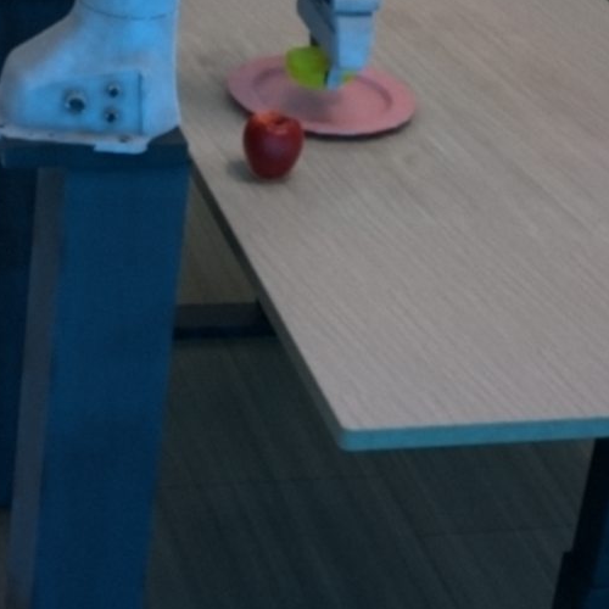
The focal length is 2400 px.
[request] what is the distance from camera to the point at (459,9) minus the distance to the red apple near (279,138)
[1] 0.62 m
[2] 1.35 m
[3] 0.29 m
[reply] [1] 0.62 m
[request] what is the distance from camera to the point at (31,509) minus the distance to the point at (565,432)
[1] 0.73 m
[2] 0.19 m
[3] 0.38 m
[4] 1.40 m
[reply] [3] 0.38 m
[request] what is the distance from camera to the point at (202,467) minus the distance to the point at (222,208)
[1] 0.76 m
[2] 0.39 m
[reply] [1] 0.76 m
